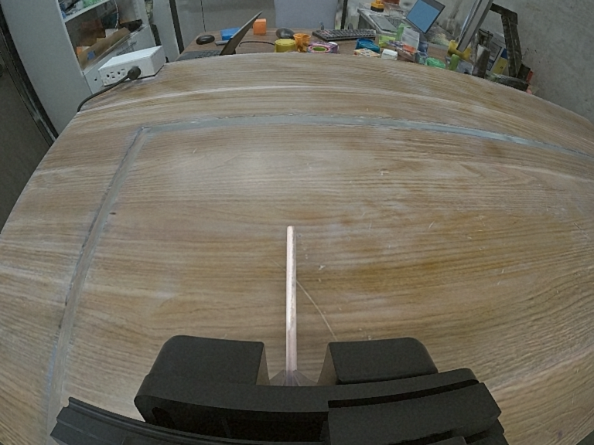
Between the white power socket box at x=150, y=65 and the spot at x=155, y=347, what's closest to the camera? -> the spot at x=155, y=347
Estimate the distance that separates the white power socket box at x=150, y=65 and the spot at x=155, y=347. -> 52.1 cm
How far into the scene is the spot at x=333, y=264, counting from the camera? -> 23.9 cm
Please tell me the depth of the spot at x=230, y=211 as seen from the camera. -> 27.0 cm
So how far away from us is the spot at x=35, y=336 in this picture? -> 17.7 cm
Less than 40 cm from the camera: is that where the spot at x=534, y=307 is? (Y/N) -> Y
